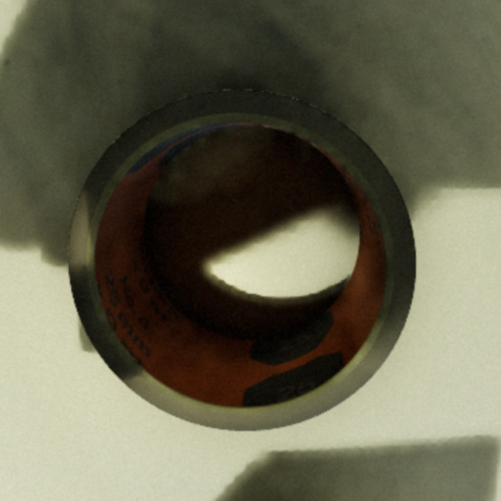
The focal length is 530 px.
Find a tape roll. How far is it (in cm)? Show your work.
Location: (357, 320)
Endpoints: (67, 260), (415, 260)
Span in the image = 415 - 67 = 348 px
True span: about 4.5 cm
Depth = focal length * true span / span in the image = 530 * 4.5 / 348 = 6.9 cm
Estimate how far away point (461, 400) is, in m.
0.097
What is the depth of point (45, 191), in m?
0.090
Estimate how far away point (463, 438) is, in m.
0.099
